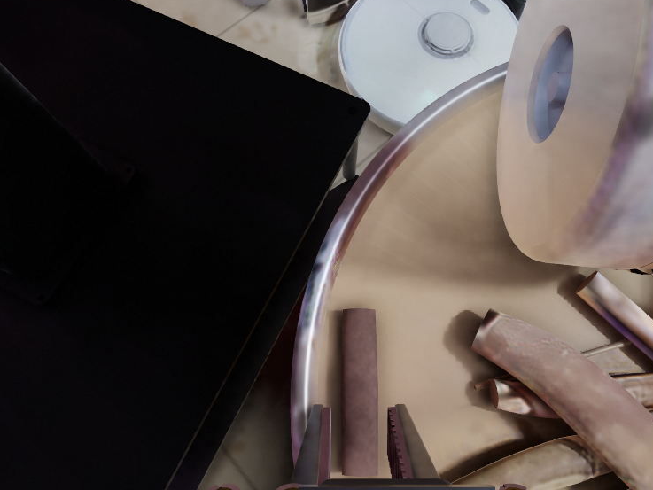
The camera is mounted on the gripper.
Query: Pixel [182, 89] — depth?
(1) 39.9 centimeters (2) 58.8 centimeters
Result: 2
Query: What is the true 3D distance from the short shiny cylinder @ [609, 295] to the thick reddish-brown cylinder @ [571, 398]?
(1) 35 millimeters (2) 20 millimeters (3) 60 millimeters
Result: 3
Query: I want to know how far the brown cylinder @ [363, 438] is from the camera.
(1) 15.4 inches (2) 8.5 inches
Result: 2
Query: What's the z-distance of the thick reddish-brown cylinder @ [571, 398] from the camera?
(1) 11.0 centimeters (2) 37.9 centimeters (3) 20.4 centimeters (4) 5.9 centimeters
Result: 3
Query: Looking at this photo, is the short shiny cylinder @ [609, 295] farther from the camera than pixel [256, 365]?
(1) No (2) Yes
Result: 1
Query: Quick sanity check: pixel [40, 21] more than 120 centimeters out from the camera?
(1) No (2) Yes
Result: 1
